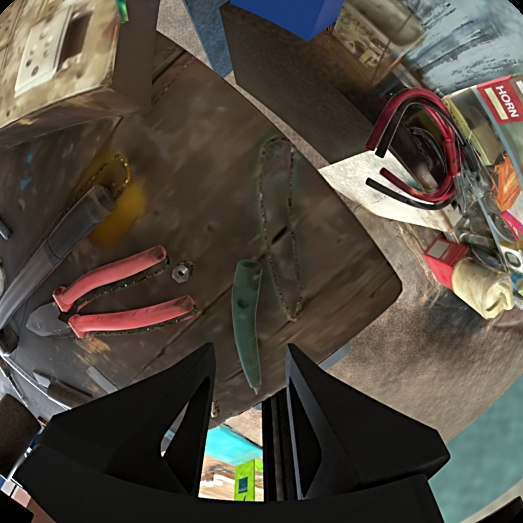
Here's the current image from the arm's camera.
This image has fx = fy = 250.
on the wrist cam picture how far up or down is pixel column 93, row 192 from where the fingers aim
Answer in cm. Up by 7.2 centimetres
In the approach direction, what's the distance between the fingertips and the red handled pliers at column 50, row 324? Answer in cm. 5.1 centimetres
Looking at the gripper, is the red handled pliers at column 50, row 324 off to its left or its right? Left
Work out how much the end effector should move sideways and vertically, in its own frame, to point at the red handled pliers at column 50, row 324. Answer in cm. Left by 18.6 centimetres / down by 3.4 centimetres
